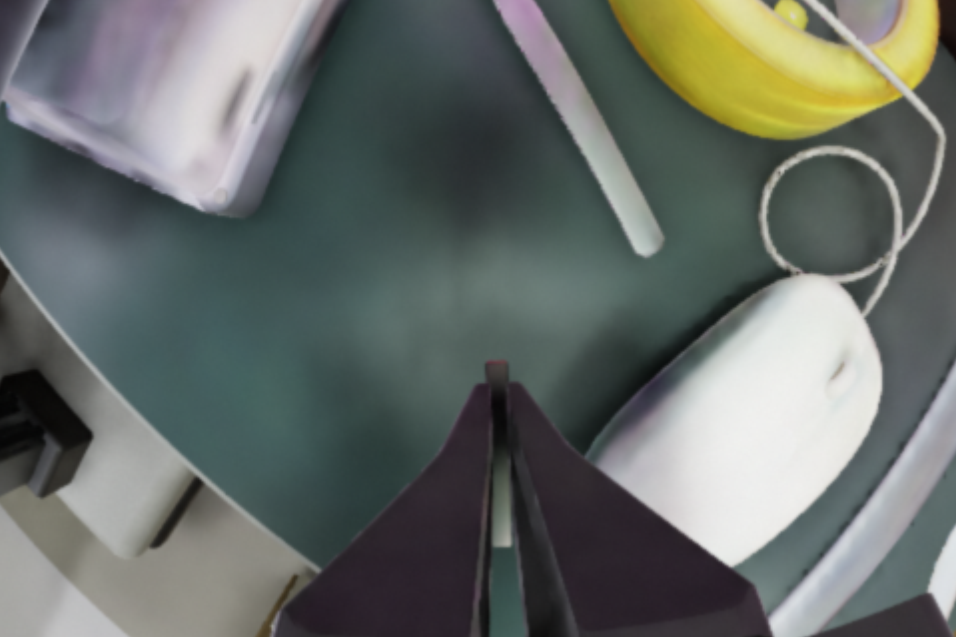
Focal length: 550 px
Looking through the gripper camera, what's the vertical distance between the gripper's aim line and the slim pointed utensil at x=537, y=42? up 0.068 meters
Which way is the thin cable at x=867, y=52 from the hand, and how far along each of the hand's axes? right 0.096 meters / up 0.079 meters / forward 0.031 meters
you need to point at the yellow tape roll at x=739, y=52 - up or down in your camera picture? up
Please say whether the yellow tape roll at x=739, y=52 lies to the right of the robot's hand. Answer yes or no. yes
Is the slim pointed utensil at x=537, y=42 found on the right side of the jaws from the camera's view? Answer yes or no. yes
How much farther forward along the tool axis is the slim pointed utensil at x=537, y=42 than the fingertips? 0.076 meters
